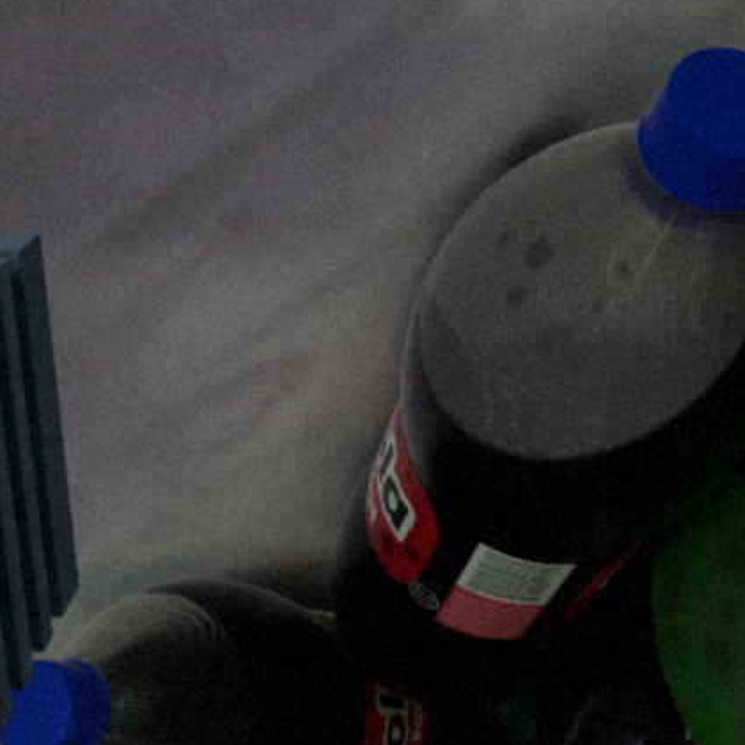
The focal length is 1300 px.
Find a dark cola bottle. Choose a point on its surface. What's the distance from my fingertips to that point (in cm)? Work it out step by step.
Where the fingertips would meet: pixel (424, 417), depth ~ 8.2 cm
Dark cola bottle: pixel (643, 318), depth ~ 28.7 cm
Ahead = object depth - fingertip depth = 28.7 - 8.2 = 20.5 cm
Right of the fingertips ~ 4.9 cm
Down from the fingertips ~ -1.2 cm
Total distance = sqrt(ahead**2 + right**2 + down**2) = sqrt(20.5**2 + 4.9**2 + (-1.2)**2) = 21.1 cm
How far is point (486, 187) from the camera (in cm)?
34.9
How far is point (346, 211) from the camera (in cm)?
33.0
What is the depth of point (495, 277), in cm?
30.5
